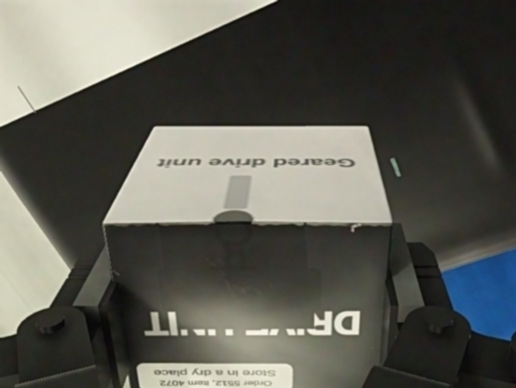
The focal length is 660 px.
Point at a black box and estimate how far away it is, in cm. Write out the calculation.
Location: (226, 208)
Edges: (108, 264), (390, 264)
Size in pixels = 390 − 108 = 282 px
True size ≈ 5.7 cm
Depth = focal length × true size / size in pixels = 660 × 5.7 / 282 = 13.3 cm
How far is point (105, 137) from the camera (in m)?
0.392
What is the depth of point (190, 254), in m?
0.133
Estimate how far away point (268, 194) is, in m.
0.139
